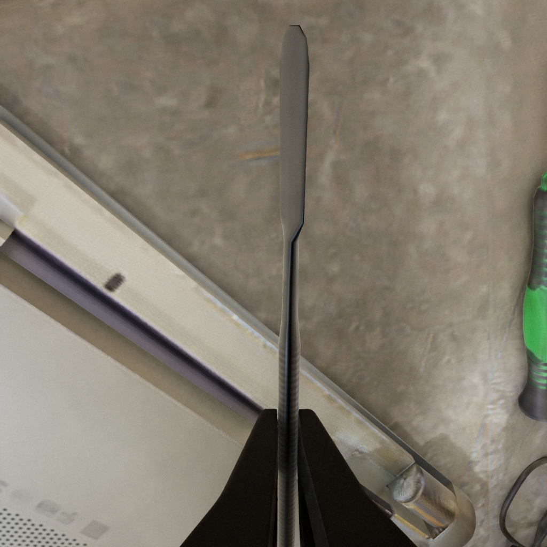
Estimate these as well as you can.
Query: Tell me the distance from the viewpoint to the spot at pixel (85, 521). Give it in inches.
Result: Around 6.2 inches.
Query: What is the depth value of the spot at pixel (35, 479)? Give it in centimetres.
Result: Close to 14.5 centimetres.
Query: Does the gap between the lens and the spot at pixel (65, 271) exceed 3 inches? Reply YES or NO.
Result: YES.
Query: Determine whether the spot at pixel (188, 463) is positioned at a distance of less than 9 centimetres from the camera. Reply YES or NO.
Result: NO.
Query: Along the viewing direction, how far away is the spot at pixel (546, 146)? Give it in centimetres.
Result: It's 14.9 centimetres away.
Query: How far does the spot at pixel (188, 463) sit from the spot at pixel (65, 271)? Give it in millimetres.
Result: It comes to 71 millimetres.
